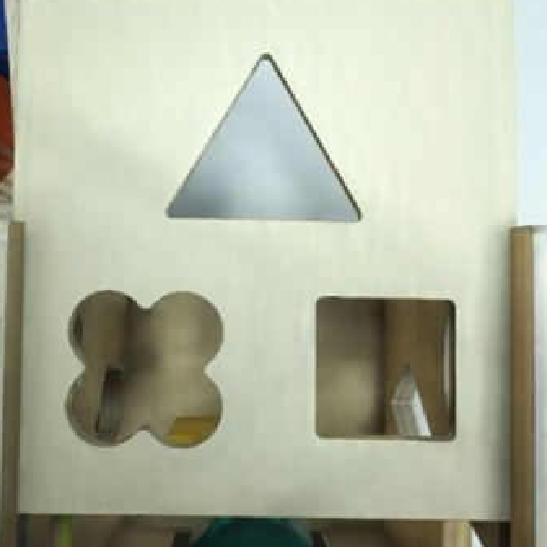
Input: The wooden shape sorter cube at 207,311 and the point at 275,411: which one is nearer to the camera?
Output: the point at 275,411
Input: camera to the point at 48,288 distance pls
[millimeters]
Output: 131mm
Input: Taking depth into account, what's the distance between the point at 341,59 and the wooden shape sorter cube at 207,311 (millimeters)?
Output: 143mm
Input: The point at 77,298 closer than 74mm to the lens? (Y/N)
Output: N
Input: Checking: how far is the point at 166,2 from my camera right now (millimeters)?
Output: 133mm
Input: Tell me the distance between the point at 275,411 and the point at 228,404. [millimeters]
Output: 12mm
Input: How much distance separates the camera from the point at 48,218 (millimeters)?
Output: 131mm
